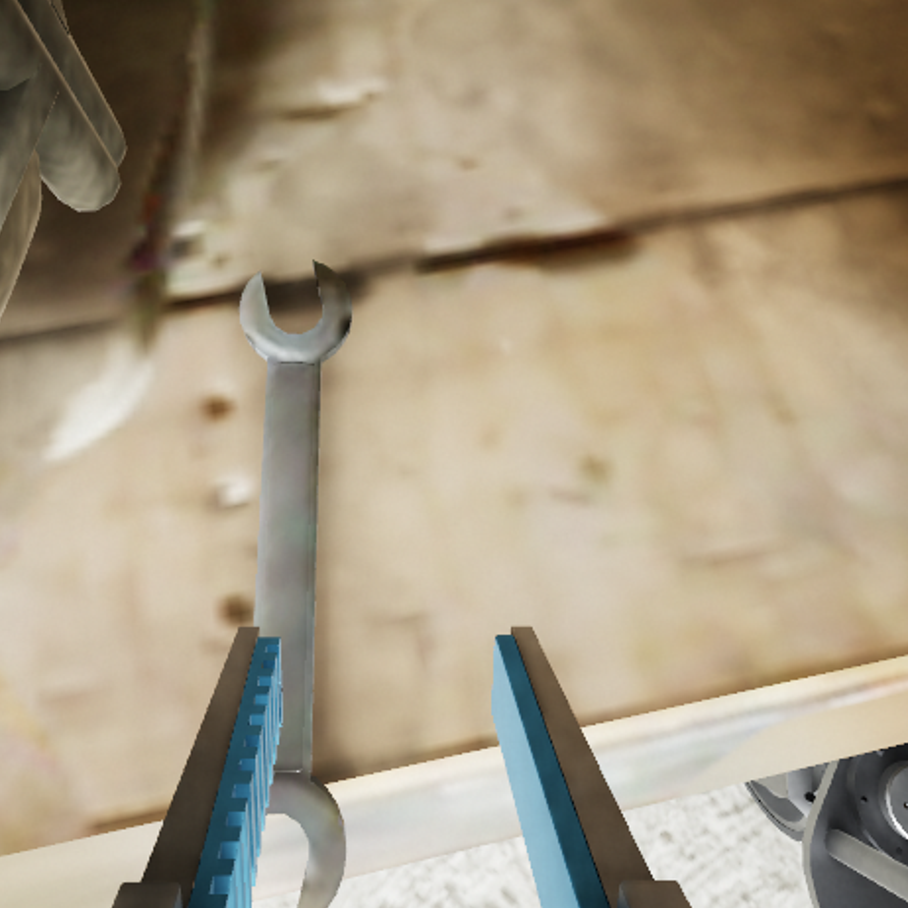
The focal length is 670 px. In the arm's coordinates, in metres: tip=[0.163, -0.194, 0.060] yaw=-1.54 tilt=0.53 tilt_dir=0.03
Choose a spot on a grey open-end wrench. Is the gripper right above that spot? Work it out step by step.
Grey open-end wrench: pixel (301, 798)
Where the gripper would land: (381, 655)
Error right in the picture: about -0.016 m
Error up in the picture: about -0.026 m
Picture right, in the arm's axes = (cos(yaw), sin(yaw)) = (cos(-1.54), sin(-1.54)) = (0.031, -1.000)
Picture up, in the arm's axes = (-sin(yaw), cos(yaw)) = (1.000, 0.031)
Move = error right * picture right + error up * picture up = -0.016 * (0.031, -1.000) + (-0.026) * (1.000, 0.031) = (-0.026, 0.015) m
Target = tip + move = (0.163, -0.194) + (-0.026, 0.015) = (0.137, -0.179) m
Distance to move = sqrt((-0.026)^2 + 0.015^2) = 0.030 m
Lined up (within 0.02 m)? 0.030 >= 0.02, so no
